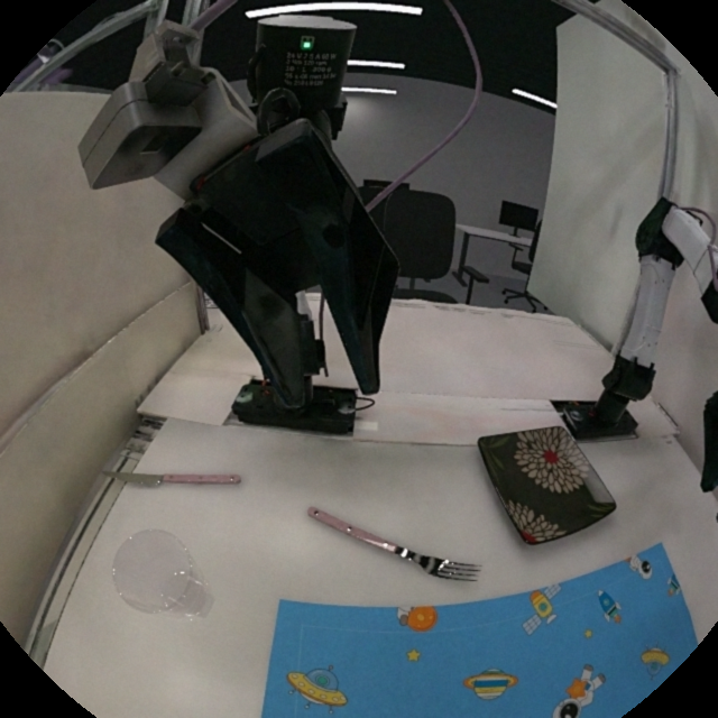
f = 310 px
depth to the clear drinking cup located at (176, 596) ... 21 centimetres
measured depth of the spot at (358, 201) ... 12 centimetres
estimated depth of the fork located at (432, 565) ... 28 centimetres
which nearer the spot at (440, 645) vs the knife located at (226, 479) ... the spot at (440, 645)
